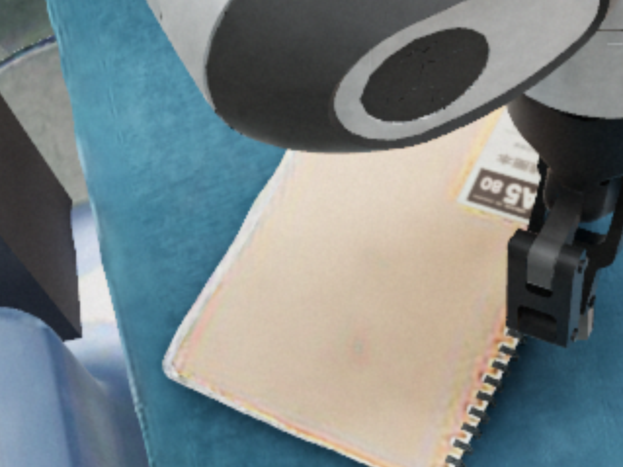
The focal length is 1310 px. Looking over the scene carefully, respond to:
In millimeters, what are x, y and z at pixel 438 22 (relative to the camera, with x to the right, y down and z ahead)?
(28, -47, 300)

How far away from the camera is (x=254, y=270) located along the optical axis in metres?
0.649

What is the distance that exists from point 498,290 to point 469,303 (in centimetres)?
1.5

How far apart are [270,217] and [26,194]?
430mm

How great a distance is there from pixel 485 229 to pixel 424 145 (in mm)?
57

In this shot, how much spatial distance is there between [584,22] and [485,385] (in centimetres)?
29.6

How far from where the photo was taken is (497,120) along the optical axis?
0.666m

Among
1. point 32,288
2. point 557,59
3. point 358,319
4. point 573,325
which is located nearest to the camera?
point 557,59

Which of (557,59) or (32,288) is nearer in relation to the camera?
(557,59)

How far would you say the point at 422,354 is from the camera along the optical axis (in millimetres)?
612

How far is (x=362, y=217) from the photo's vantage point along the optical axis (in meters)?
0.653

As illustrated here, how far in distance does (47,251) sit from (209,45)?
782 mm

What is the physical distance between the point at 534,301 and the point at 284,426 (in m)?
0.167

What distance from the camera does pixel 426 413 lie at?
23.55 inches

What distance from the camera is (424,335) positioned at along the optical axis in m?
0.617

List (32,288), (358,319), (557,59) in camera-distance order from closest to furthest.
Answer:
(557,59)
(358,319)
(32,288)

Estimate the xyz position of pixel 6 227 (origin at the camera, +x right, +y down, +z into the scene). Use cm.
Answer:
(-22.9, -0.5, 96.8)

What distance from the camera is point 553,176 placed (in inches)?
18.52

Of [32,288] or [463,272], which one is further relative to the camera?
[32,288]

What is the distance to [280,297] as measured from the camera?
0.639 meters

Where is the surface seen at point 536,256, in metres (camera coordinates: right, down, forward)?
(0.078, 0.008, 0.463)

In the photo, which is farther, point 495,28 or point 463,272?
point 463,272

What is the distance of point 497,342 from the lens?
608 millimetres
